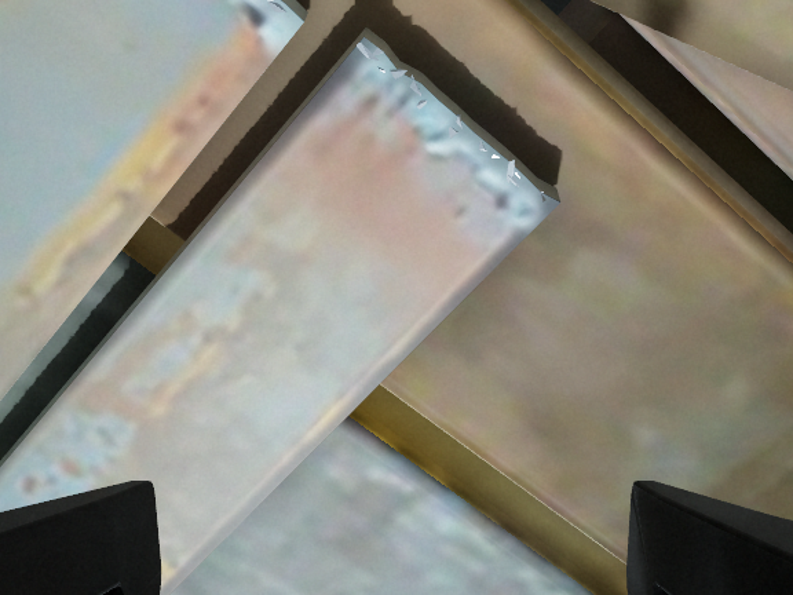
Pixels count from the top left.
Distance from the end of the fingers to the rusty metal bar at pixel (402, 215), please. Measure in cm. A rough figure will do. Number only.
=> 7
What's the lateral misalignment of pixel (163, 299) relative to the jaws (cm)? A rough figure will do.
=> left by 4
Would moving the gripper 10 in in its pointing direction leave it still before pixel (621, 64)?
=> Nope.
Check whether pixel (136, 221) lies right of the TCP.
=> Nope.
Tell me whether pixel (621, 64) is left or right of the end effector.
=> right
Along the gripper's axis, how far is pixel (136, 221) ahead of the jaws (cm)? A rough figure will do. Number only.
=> 6
